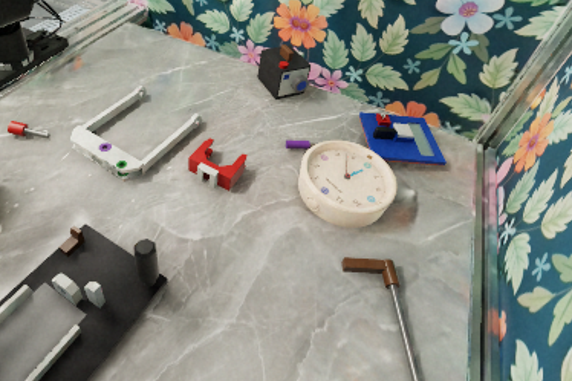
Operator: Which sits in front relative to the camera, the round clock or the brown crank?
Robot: The brown crank
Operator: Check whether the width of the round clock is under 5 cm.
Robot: No
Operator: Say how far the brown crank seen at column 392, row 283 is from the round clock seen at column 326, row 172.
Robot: Approx. 16 cm
